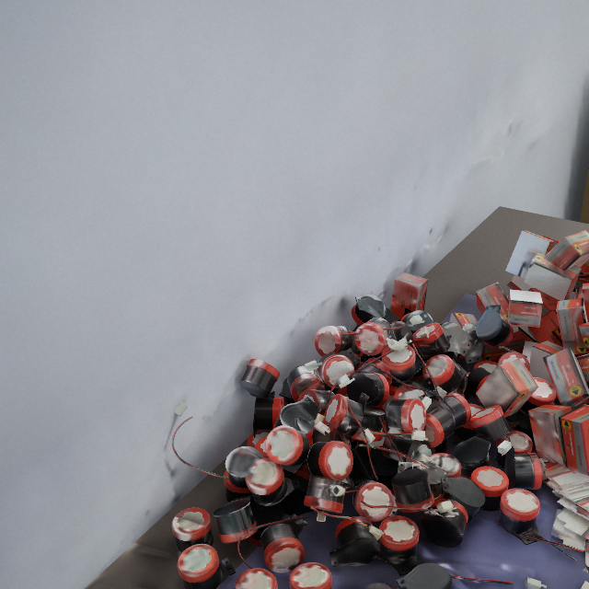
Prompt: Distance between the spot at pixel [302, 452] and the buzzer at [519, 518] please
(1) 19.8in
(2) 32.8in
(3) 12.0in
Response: 3

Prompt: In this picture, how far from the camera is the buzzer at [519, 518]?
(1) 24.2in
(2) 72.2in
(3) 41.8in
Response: 3

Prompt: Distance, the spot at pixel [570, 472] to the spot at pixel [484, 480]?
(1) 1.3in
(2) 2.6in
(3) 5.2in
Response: 3

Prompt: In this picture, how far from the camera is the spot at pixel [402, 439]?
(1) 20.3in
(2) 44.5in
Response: 2

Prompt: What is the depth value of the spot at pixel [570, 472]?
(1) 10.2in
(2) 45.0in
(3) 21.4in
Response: 2

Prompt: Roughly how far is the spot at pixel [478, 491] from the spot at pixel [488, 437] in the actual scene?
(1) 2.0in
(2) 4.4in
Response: 2

